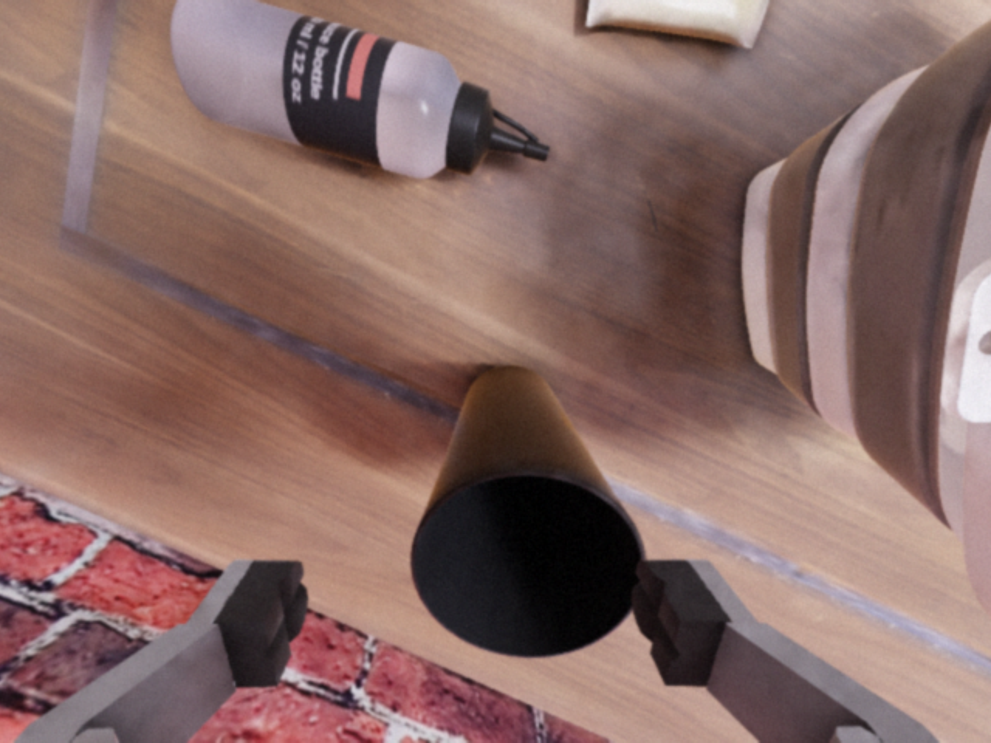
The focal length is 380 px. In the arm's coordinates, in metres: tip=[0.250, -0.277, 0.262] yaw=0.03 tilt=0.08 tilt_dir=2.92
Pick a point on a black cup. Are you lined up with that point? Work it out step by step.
Black cup: at (517, 489)
Going straight down, the gripper lands at: (486, 352)
Offset right in the picture ~ 0.024 m
Offset up in the picture ~ -0.080 m
Picture right, in the arm's axes = (cos(yaw), sin(yaw)) = (cos(0.03), sin(0.03)) = (1.000, 0.030)
Picture up, in the arm's axes = (-sin(yaw), cos(yaw)) = (-0.030, 1.000)
Move = offset right * picture right + offset up * picture up = 0.024 * (1.000, 0.030) + (-0.080) * (-0.030, 1.000) = (0.026, -0.079) m
New position = tip + move = (0.250, -0.277) + (0.026, -0.079) = (0.276, -0.356) m
Length of the move = sqrt(0.026**2 + (-0.079)**2) = 0.083 m
Lined up (within 0.02 m)? 0.083 >= 0.02, so no
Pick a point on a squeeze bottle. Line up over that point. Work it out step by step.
Squeeze bottle: at (299, 58)
Going straight down, the gripper lands at: (486, 352)
Offset right in the picture ~ -0.095 m
Offset up in the picture ~ 0.168 m
Picture right, in the arm's axes = (cos(yaw), sin(yaw)) = (cos(0.03), sin(0.03)) = (1.000, 0.030)
Picture up, in the arm's axes = (-sin(yaw), cos(yaw)) = (-0.030, 1.000)
Move = offset right * picture right + offset up * picture up = -0.095 * (1.000, 0.030) + 0.168 * (-0.030, 1.000) = (-0.100, 0.165) m
New position = tip + move = (0.250, -0.277) + (-0.100, 0.165) = (0.150, -0.112) m
Length of the move = sqrt((-0.100)**2 + 0.165**2) = 0.193 m
Lined up before the move (within 0.02 m)? 0.193 >= 0.02, so no
